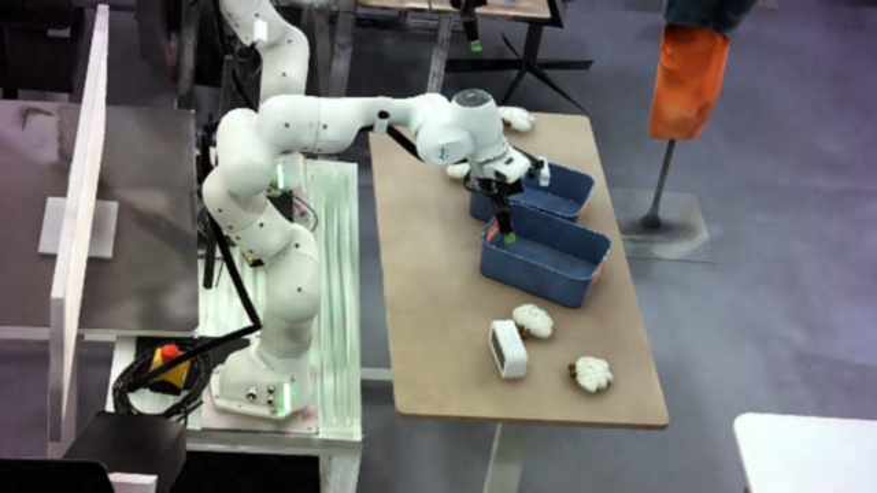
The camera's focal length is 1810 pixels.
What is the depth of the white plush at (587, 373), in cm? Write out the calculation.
Real span ~ 9.4 cm
Edges: (569, 373), (610, 373)
Apparent span = 610 - 569 = 41 px
Depth = focal length * real span / apparent span = 1810 * 9.4 / 41 = 415.0 cm
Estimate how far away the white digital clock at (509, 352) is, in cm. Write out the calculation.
Real span ~ 14.0 cm
Edges: (497, 320), (519, 377)
Apparent span = sqrt((519 - 497)**2 + (377 - 320)**2) = 61 px
Depth = focal length * real span / apparent span = 1810 * 14.0 / 61 = 415.4 cm
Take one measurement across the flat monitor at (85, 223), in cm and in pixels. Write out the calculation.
Real span ~ 17.1 cm
Edges: (44, 217), (115, 229)
Apparent span = sqrt((115 - 44)**2 + (229 - 217)**2) = 72 px
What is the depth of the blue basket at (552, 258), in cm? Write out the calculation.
Real span ~ 29.0 cm
Edges: (484, 232), (600, 276)
Apparent span = sqrt((600 - 484)**2 + (276 - 232)**2) = 124 px
Depth = focal length * real span / apparent span = 1810 * 29.0 / 124 = 423.3 cm
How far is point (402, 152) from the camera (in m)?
4.607
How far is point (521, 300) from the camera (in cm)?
419.5
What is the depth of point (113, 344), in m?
5.135
